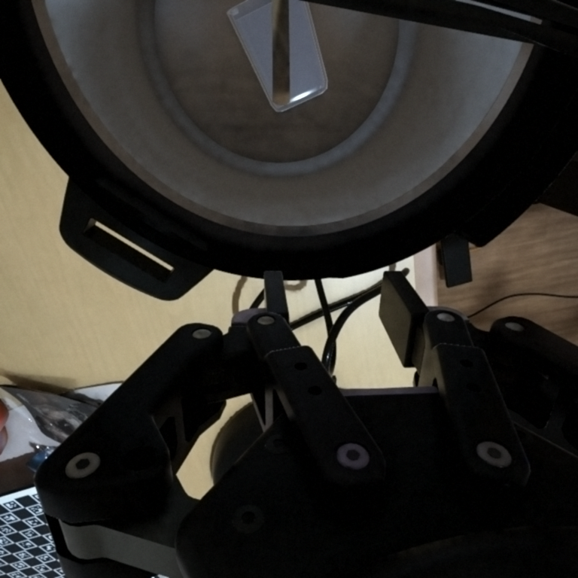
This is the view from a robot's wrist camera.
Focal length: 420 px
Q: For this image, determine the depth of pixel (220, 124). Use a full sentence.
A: The camera sees pixel (220, 124) at a depth of 33.9 cm.
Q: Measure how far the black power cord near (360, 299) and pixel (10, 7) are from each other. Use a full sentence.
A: Measured in 3D, the distance from the black power cord near (360, 299) to pixel (10, 7) is 28.4 cm.
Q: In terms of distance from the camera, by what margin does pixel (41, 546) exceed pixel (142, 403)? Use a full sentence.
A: The depth of pixel (41, 546) exceeds that of pixel (142, 403) by 47.1 cm.
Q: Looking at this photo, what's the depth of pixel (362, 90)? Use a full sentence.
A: The camera sees pixel (362, 90) at a depth of 33.5 cm.
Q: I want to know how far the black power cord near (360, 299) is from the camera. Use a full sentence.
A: The z-distance from the camera to the black power cord near (360, 299) is 35.8 cm.
